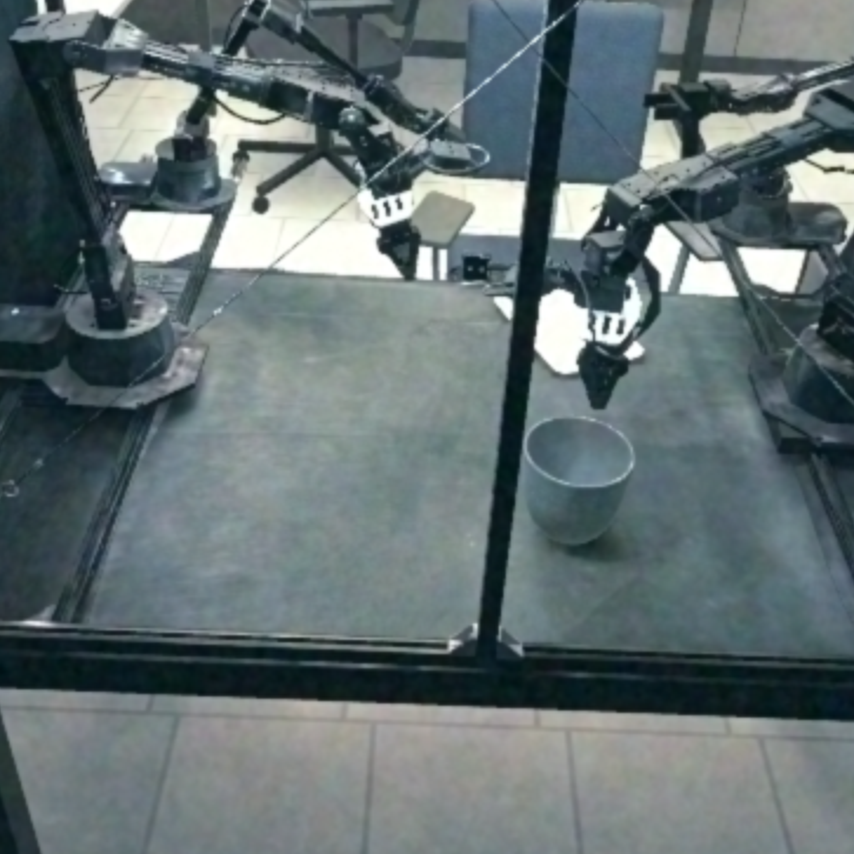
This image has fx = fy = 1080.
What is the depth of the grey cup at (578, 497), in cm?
125.1
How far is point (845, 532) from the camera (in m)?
1.244
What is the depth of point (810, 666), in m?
1.080
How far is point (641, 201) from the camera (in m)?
1.046
